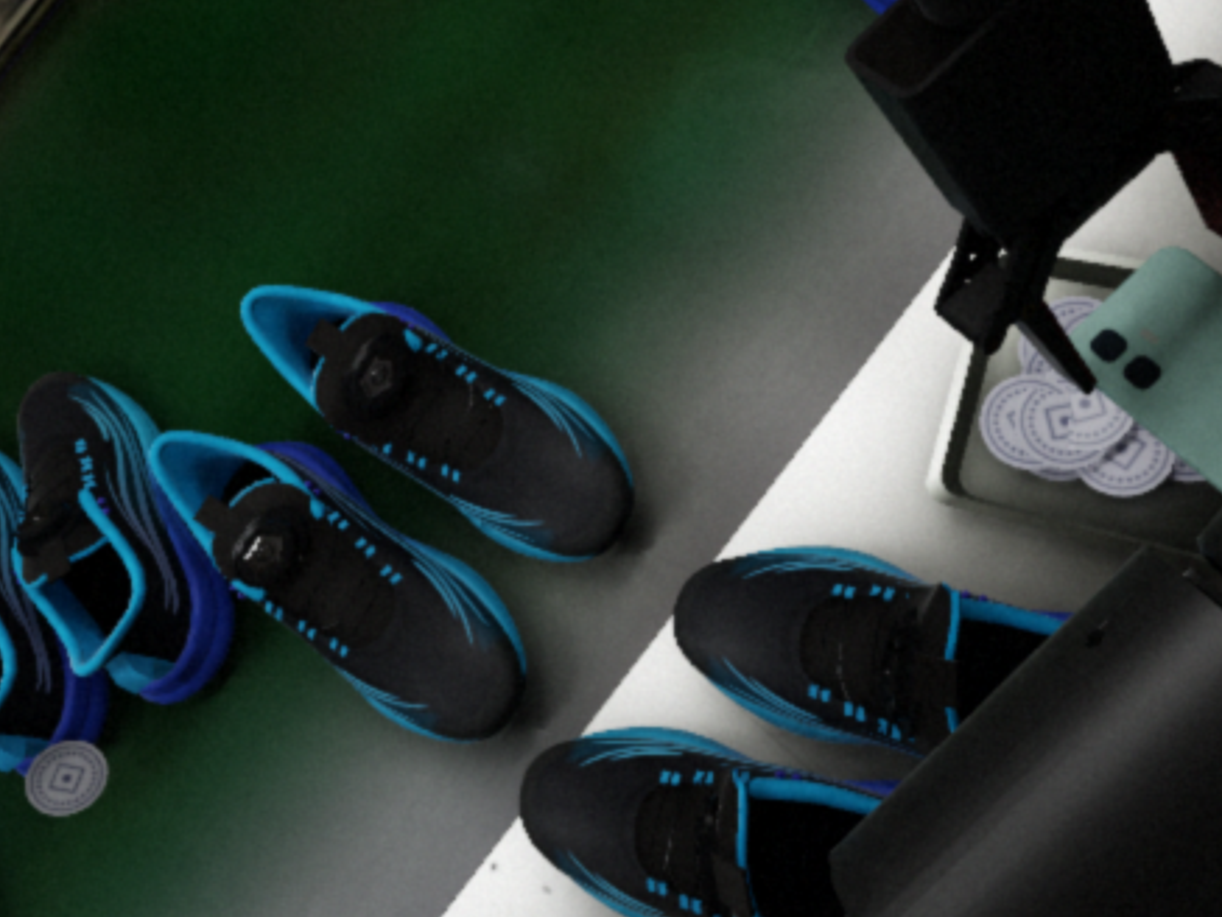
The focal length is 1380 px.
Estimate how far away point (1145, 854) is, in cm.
24.5
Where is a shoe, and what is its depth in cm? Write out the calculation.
Pixel: (345, 574)
Edge pixels: (168, 431), (514, 712)
Size in the image = √((514 − 168)² + (712 − 431)²) = 446 px
True size ≈ 27.4 cm
Distance from the camera = focal length × true size ÷ size in the image = 1380 × 27.4 ÷ 446 = 84.8 cm
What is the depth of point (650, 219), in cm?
90.1
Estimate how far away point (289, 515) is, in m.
0.806
